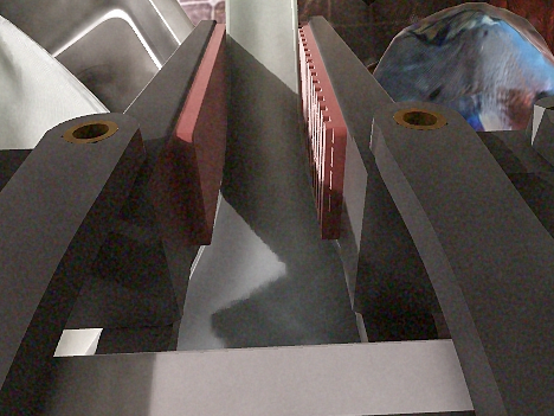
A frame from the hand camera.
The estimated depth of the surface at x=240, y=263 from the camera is 9.4 cm.
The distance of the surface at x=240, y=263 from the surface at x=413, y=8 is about 112.6 cm.
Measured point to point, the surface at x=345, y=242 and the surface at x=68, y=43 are 29.5 cm apart.
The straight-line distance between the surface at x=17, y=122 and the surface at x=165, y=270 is 24.7 cm.
